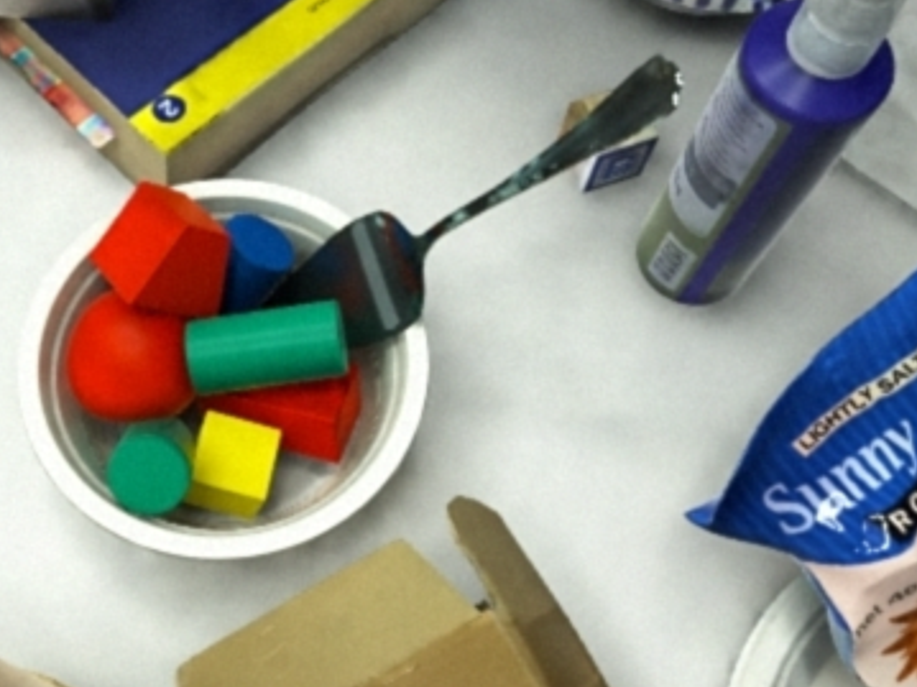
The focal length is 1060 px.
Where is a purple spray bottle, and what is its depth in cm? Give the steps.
Location: (770, 151)
Opposite edges: (697, 124), (815, 188)
Size in pixels = sqrt((815 - 697)^2 + (188 - 124)^2) = 134 px
Actual size ≈ 4.8 cm
Distance from the camera = focal length * actual size / size in pixels = 1060 * 4.8 / 134 = 38.0 cm
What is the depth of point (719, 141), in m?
0.384
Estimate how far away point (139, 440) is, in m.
0.376
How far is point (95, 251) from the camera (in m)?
0.410
